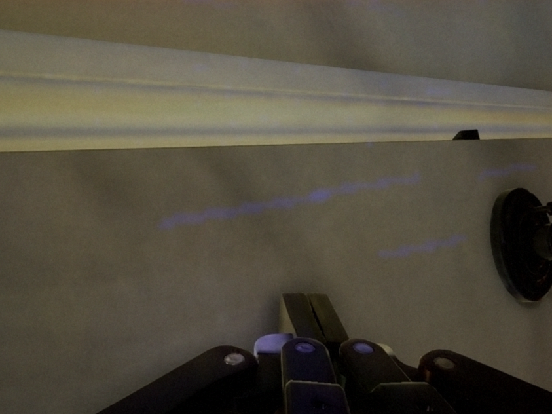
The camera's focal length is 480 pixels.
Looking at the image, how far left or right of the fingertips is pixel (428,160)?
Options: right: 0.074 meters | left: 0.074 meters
right: 0.074 meters
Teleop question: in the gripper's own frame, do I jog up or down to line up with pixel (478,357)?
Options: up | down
down
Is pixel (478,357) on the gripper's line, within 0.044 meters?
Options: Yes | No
No
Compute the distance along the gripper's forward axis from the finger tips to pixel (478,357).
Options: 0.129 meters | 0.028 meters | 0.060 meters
0.060 meters
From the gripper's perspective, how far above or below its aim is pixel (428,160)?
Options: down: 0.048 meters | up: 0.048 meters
up: 0.048 meters
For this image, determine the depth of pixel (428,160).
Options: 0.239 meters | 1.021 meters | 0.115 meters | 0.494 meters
0.239 meters
